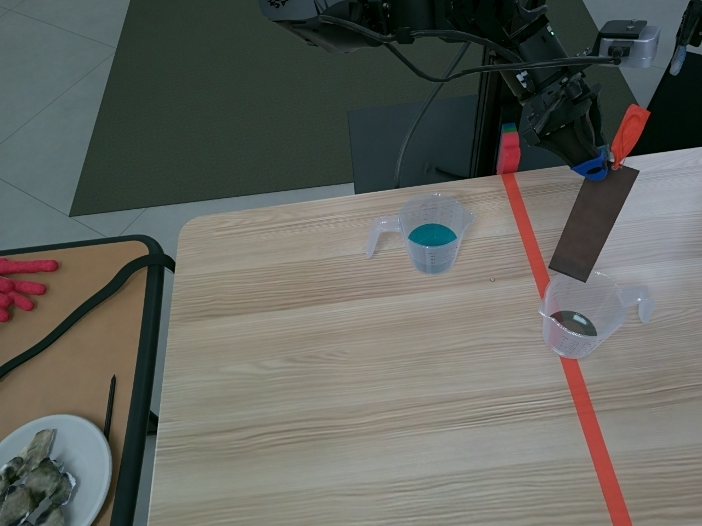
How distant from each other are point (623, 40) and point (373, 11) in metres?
0.24

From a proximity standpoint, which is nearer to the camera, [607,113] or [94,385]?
[94,385]

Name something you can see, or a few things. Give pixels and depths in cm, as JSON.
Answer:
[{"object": "clear measuring cup", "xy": [563, 303], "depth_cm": 73.9}, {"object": "red strip", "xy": [596, 228], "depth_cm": 59.1}]

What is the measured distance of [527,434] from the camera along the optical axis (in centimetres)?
67.2

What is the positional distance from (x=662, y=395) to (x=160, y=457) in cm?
62.1

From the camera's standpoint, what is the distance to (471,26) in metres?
0.51

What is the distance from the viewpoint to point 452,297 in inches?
30.99

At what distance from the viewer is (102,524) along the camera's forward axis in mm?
660

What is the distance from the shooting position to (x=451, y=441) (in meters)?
0.68

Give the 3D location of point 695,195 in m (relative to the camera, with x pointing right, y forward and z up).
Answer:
(0.516, 0.841, 0.100)

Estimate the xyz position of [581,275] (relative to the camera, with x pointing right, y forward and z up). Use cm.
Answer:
(26.0, 63.3, -1.5)

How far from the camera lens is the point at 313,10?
0.57m

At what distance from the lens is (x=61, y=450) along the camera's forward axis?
28.16 inches

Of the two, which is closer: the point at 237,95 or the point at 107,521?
the point at 107,521

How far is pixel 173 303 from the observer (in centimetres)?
83.2

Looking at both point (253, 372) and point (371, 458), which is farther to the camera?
point (253, 372)

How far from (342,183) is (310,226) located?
1073 millimetres

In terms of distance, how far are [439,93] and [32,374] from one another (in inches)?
69.31
